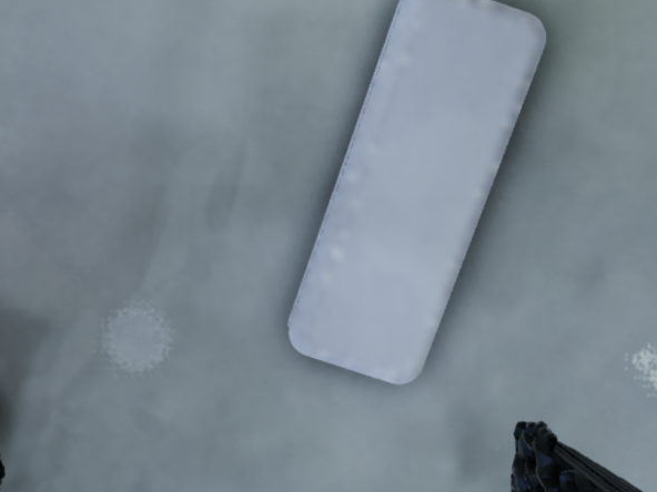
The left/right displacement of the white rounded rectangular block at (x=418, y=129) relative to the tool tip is 5.0cm to the right.
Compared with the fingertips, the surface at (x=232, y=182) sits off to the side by 1.2cm to the left.
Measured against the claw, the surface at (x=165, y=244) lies left.
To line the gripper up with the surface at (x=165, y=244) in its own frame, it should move 3.7cm to the left and 2.2cm down.
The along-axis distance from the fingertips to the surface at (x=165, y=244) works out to 12.6cm.
